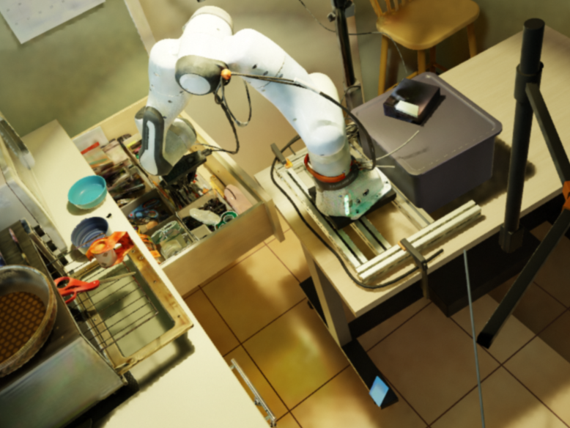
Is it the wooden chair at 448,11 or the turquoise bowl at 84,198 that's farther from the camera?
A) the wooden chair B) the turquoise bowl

A

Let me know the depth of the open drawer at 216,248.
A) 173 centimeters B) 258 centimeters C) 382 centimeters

A

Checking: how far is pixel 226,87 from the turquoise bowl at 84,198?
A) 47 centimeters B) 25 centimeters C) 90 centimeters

C

